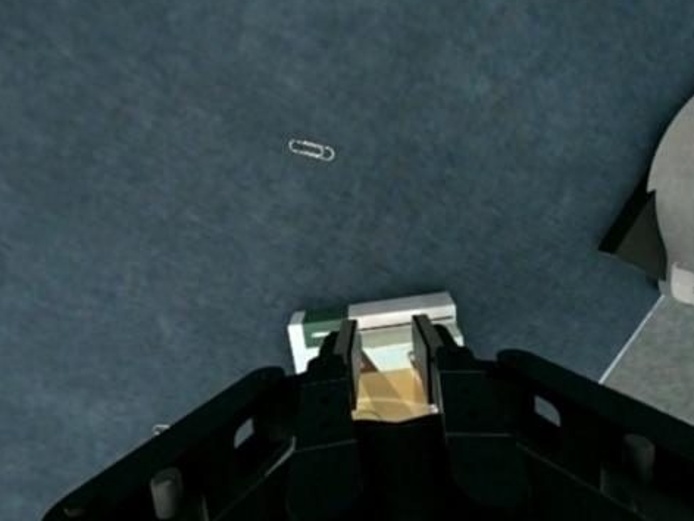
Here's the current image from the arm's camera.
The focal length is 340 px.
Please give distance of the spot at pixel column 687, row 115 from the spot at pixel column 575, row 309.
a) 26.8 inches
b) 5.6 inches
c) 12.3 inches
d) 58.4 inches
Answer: b
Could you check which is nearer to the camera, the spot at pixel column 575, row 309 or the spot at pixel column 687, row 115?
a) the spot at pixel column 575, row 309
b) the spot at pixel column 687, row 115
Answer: b
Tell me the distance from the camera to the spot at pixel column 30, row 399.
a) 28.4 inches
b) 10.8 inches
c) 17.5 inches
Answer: b
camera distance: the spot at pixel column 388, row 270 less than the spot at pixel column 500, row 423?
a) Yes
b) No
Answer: b
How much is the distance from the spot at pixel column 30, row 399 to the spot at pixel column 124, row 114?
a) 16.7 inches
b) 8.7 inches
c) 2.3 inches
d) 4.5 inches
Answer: b
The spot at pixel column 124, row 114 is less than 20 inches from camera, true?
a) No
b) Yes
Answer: b
